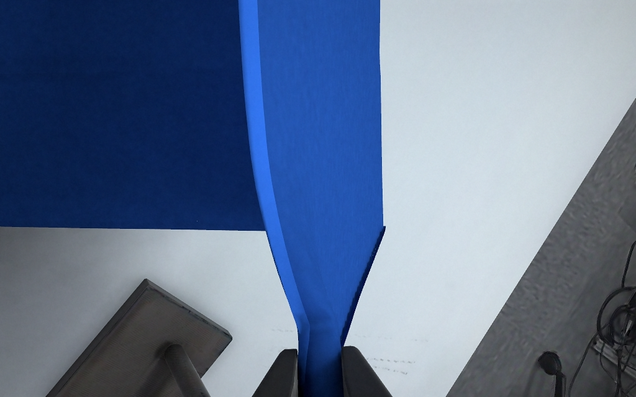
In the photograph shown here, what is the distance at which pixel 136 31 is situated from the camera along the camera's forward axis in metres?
0.249

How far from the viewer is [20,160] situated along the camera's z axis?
0.897 feet

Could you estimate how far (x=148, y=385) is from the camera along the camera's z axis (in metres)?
0.421

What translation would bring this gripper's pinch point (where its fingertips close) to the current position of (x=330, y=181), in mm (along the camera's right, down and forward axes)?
(3, -40, 43)

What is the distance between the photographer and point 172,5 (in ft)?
0.799

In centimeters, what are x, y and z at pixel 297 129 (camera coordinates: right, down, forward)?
(-0.5, -1.5, 12.4)

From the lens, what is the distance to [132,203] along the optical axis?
0.273m

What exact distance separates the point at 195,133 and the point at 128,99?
0.033 metres

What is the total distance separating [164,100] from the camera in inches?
9.94

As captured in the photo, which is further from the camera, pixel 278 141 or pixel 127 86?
pixel 127 86

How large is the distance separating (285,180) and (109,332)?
1.082 ft

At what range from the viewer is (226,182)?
0.261 m

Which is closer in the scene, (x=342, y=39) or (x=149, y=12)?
(x=342, y=39)

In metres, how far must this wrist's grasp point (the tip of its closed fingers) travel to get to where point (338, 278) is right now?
0.058

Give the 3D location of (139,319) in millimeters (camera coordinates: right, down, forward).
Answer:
(-126, 86, 403)

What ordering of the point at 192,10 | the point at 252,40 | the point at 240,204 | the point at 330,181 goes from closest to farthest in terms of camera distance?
1. the point at 252,40
2. the point at 330,181
3. the point at 192,10
4. the point at 240,204

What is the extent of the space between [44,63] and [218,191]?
0.098m

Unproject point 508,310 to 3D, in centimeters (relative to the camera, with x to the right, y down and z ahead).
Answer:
(60.6, 35.6, 181.5)

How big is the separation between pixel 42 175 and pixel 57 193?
0.011 metres

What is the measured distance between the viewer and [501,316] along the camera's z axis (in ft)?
5.925

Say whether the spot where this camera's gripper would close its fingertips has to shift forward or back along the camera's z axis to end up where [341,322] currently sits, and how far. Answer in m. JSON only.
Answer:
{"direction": "forward", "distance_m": 0.062}

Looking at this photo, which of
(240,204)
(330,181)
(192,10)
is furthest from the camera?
(240,204)

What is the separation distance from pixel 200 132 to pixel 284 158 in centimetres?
15.0

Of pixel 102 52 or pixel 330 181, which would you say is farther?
pixel 102 52

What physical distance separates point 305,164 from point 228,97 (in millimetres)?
128

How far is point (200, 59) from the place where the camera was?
0.245 metres

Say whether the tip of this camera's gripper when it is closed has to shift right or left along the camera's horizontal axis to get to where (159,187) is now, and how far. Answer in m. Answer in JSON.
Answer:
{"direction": "left", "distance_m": 0.075}
